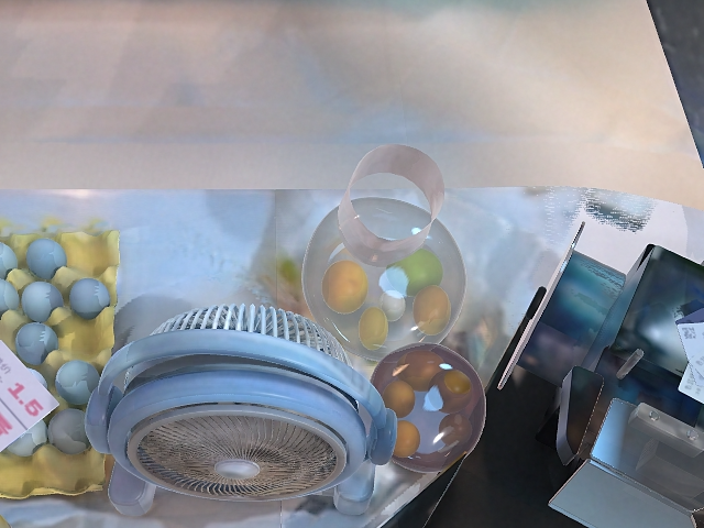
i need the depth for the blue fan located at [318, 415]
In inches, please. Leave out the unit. 24.9
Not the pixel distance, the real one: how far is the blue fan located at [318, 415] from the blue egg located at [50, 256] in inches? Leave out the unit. 15.6
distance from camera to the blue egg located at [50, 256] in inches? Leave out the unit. 34.0
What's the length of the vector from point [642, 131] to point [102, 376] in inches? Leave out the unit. 72.5
